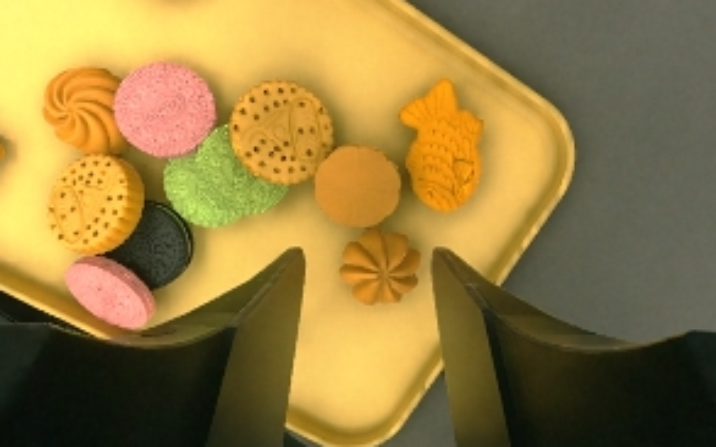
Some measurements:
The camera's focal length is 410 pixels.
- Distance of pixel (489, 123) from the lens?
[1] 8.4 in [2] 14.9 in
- 1
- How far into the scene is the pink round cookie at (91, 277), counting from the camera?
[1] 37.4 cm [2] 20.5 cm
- 2
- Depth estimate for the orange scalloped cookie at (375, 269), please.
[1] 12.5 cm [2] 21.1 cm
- 2
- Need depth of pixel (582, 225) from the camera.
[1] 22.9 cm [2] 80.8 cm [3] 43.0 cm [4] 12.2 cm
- 1
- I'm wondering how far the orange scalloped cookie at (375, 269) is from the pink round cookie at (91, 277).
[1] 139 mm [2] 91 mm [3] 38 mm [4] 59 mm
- 1
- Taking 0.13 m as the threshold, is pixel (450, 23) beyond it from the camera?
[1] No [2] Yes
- 2
